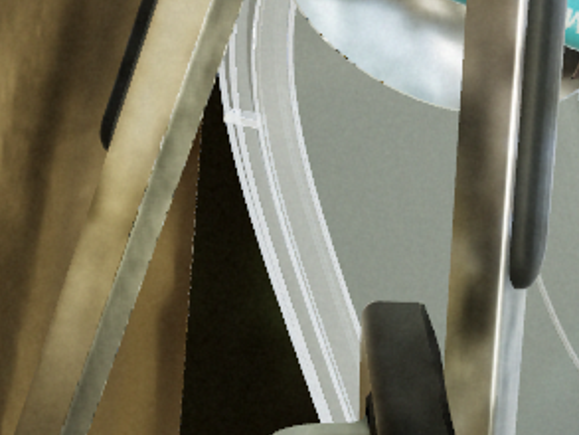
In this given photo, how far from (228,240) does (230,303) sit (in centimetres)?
1.5

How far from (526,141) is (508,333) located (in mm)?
26

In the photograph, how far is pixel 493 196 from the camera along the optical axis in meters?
0.176

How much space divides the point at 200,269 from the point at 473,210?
0.491 ft

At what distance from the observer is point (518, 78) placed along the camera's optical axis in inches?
6.71

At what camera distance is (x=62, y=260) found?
0.278m

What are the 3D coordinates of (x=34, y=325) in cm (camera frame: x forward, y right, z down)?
(27.4, -4.8, 2.0)

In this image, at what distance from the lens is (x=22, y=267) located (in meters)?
0.264

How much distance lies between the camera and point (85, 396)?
0.734ft

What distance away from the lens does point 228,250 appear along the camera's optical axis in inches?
12.45

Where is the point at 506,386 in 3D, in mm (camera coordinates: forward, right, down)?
(187, 28, 22)

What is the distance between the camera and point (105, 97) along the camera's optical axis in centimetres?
28.0

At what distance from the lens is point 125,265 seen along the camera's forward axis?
0.214 m

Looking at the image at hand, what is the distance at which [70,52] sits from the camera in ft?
0.863

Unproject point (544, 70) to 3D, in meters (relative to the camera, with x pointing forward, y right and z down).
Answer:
(0.171, 0.030, -0.017)
